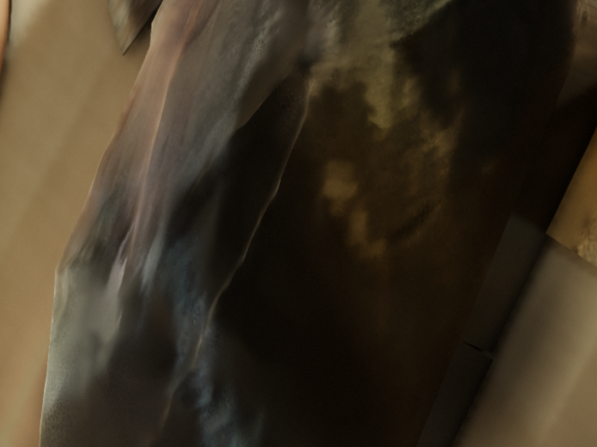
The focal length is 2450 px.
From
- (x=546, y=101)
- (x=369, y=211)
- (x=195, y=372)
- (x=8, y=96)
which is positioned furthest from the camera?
(x=8, y=96)

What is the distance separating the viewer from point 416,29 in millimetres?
528

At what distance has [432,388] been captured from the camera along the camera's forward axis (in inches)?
19.91

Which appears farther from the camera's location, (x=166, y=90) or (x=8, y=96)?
(x=8, y=96)

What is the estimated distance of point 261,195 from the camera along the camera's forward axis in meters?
0.552

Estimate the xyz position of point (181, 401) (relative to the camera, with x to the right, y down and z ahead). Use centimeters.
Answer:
(-2.7, 4.1, 56.5)

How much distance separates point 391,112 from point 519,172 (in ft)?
0.134

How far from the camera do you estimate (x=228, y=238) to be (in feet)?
1.835

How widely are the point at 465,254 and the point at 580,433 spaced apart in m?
0.046

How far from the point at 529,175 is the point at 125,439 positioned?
0.140 m

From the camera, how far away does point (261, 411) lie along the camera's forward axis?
1.783 ft

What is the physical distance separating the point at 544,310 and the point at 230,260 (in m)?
0.087

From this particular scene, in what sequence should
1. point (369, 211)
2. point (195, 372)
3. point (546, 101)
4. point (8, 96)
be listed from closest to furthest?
point (546, 101), point (369, 211), point (195, 372), point (8, 96)

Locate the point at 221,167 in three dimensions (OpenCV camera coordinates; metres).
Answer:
(-0.018, -0.013, 0.564)

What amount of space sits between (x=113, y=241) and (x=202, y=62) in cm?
5.5

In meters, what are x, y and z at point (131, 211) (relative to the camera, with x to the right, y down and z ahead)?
(-0.041, -0.003, 0.604)

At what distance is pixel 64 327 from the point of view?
2.054ft

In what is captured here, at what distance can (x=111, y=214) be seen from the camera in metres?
0.614

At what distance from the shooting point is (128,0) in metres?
0.693

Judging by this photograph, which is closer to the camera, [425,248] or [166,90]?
[425,248]

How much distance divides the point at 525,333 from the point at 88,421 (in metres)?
0.139

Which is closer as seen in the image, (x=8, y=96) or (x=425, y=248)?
(x=425, y=248)

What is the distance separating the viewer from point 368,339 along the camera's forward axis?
0.522 meters
